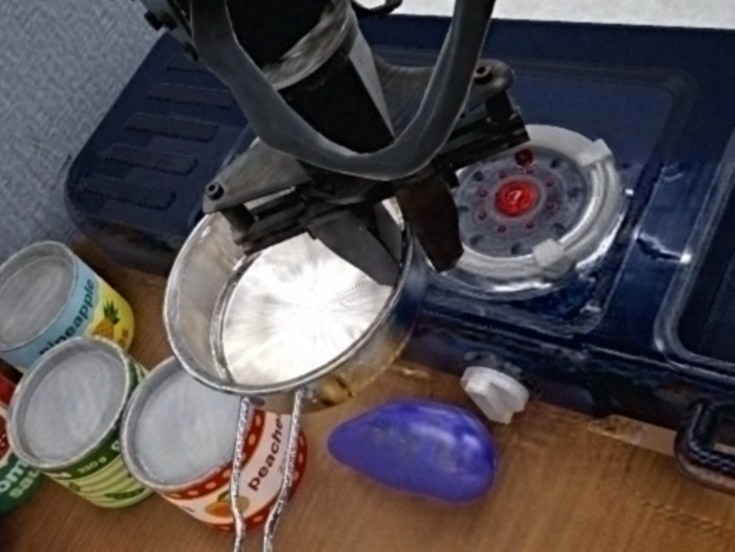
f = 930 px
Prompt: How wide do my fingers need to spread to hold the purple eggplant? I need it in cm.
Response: 3.8 centimeters.

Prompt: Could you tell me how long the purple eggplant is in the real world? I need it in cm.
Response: 7.1 centimeters.

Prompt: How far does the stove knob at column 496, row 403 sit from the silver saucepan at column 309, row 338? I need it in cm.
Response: 9.0 centimeters.

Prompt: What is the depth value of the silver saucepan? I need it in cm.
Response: 34.6 centimeters.

